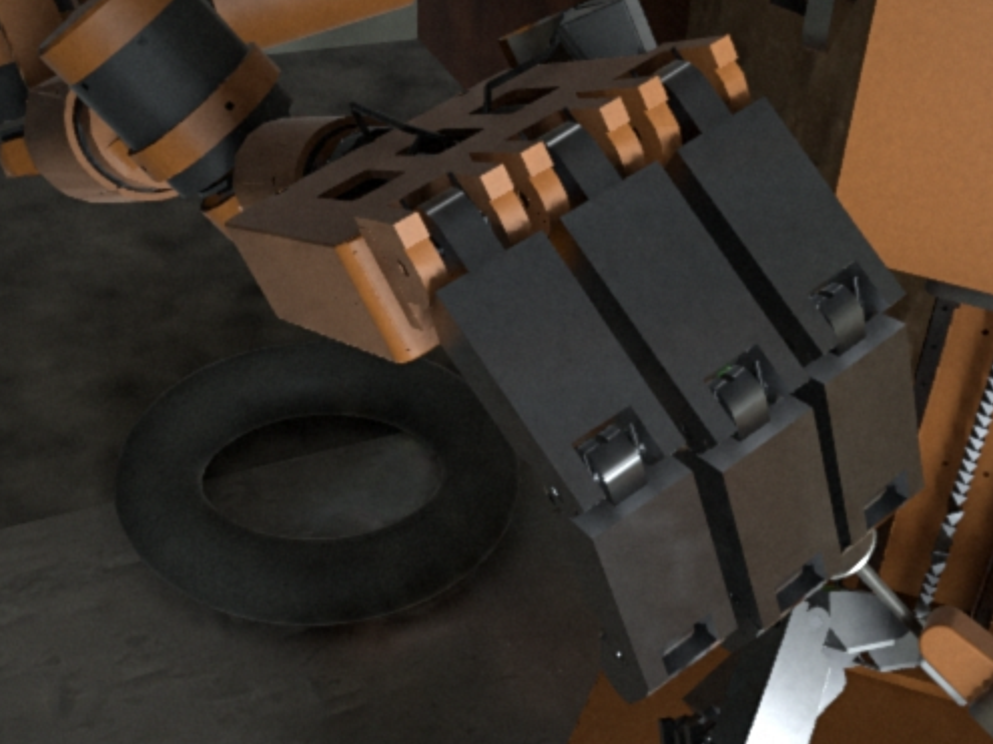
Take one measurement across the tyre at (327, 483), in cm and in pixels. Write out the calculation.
True span: about 52.0 cm
Edge pixels: (114, 483), (519, 483)
Span in the image = 519 - 114 = 405 px
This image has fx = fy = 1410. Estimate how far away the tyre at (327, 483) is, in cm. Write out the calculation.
Distance from the camera = focal length * true span / span in the image = 1410 * 52.0 / 405 = 181.0 cm
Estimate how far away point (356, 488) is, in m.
2.005
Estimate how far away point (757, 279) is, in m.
0.365
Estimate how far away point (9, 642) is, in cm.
171.4
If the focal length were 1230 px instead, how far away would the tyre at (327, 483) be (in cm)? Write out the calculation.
Distance from the camera = focal length * true span / span in the image = 1230 * 52.0 / 405 = 157.9 cm
